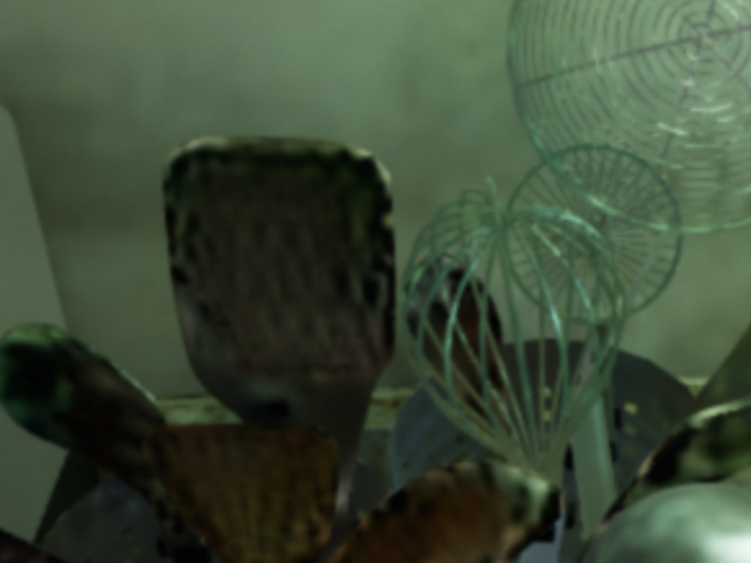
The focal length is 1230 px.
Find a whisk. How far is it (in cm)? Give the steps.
Pixel: (496, 213)
Edges: (460, 428), (556, 206)
Span in pixels = sqrt((556 - 460)^2 + (428 - 206)^2) = 242 px
Actual span ≈ 7.6 cm
Depth = focal length * actual span / span in pixels = 1230 * 7.6 / 242 = 38.6 cm
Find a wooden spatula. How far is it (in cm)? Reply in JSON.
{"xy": [285, 535], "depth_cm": 38.8}
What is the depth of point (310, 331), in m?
0.402
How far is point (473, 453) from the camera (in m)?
0.515
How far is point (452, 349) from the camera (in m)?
0.446
